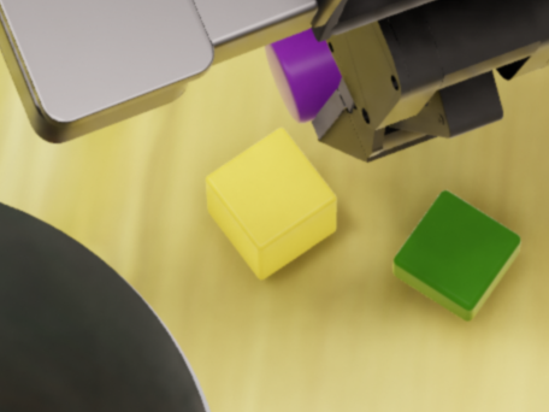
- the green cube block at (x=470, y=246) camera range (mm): 1160
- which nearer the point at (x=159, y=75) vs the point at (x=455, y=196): point at (x=159, y=75)
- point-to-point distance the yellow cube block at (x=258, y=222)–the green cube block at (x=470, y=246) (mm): 70
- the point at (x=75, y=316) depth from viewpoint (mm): 1019
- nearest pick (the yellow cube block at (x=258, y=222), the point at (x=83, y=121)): point at (x=83, y=121)
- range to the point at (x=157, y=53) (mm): 882
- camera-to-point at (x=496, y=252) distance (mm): 1159
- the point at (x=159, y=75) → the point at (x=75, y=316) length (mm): 155
